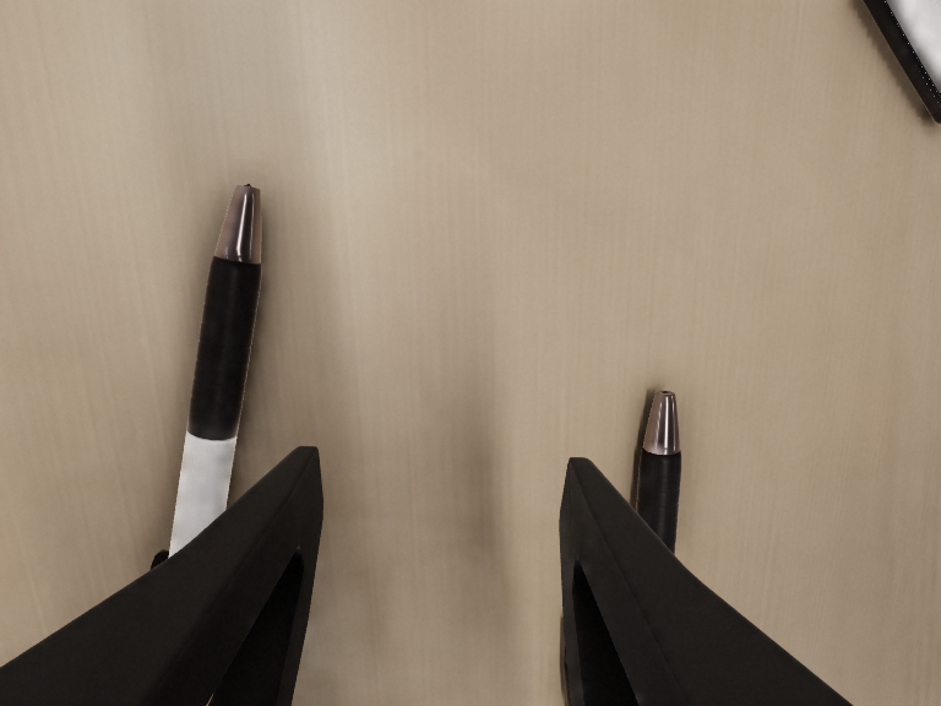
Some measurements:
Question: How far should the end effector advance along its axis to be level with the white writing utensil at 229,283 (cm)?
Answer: 4.9cm

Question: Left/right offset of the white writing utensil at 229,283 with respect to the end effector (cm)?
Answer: 4.5cm to the left

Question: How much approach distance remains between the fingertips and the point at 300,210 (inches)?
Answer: 2.7in

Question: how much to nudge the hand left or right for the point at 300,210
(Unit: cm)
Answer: 3.4cm to the left

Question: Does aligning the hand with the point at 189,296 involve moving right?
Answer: nope

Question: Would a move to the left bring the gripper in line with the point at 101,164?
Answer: yep

